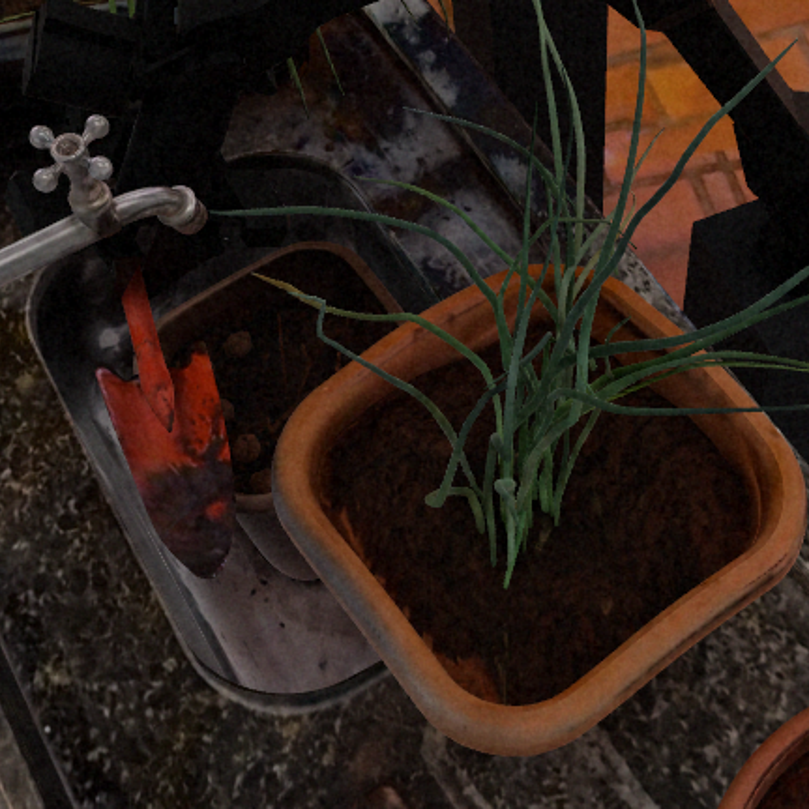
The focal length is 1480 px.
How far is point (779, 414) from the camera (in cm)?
123.0
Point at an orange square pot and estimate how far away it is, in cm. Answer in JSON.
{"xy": [482, 504], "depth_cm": 85.3}
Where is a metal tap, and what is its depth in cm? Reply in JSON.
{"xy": [171, 206], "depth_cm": 85.9}
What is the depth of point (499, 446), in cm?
75.2
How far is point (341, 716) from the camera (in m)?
1.00
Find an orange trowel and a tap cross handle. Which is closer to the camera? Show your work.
Orange trowel: at (178, 416), depth ~ 103.0 cm
Tap cross handle: at (73, 154), depth ~ 78.8 cm
Comparison: 78.8 < 103.0
Closer: tap cross handle
